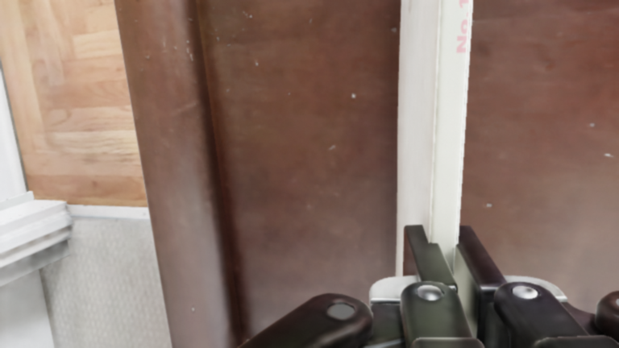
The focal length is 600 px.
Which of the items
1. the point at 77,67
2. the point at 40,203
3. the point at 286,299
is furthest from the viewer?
the point at 40,203

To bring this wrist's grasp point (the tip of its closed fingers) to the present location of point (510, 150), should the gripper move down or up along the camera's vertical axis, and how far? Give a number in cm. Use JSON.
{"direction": "up", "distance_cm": 3.3}

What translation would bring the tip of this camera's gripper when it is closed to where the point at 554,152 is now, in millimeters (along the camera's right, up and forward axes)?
(66, 32, 80)

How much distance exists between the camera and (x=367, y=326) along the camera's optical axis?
0.11m

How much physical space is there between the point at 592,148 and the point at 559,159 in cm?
1.3

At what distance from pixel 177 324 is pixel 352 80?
0.565ft

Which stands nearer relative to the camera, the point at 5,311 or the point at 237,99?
the point at 237,99

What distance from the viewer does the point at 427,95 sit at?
0.495 ft

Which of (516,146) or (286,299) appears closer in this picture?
(516,146)

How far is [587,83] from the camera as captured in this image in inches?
9.23

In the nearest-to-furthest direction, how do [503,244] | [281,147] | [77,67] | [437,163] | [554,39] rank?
1. [437,163]
2. [554,39]
3. [503,244]
4. [281,147]
5. [77,67]

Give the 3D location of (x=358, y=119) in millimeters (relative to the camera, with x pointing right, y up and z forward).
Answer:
(23, 26, 285)

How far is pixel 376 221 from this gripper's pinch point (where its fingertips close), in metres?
0.13

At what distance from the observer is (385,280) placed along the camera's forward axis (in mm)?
137

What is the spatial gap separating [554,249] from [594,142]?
0.05 m

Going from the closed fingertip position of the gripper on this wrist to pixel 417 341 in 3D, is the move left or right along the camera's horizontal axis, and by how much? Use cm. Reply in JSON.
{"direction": "left", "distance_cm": 1.7}

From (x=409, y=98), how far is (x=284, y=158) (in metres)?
0.12

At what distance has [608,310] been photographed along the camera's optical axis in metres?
0.11

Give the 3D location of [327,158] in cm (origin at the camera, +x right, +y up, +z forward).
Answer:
(0.9, 0.8, 29.8)

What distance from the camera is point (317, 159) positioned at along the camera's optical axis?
30.1cm

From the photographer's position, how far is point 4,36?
1.37 m

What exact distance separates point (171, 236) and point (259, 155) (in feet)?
0.22

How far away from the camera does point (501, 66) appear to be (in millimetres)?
248

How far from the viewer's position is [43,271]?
152.9cm

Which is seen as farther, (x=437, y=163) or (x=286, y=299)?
(x=286, y=299)

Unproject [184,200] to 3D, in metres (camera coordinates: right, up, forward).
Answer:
(-0.067, -0.015, 0.324)

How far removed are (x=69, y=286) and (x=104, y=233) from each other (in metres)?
0.22
